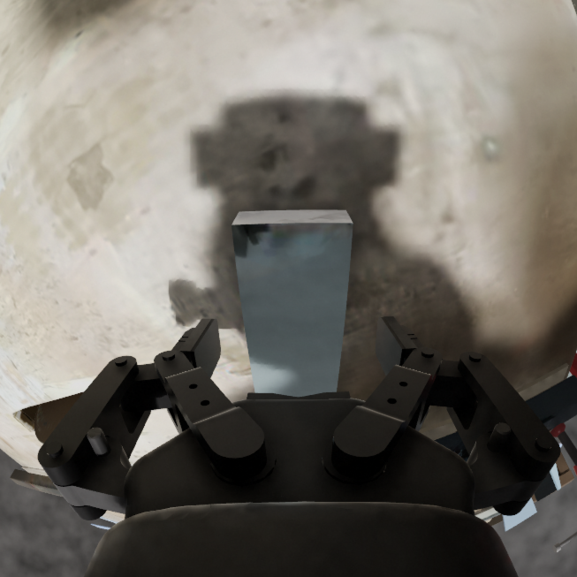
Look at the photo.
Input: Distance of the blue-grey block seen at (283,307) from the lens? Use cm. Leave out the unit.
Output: 14.4
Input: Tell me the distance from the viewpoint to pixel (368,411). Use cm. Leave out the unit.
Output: 6.5
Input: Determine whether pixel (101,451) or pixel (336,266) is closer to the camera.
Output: pixel (101,451)
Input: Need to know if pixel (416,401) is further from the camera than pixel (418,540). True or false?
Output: True.
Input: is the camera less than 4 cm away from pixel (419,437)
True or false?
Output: False.
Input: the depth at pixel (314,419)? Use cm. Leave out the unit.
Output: 7.5
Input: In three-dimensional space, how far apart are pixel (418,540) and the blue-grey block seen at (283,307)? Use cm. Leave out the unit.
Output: 12.5
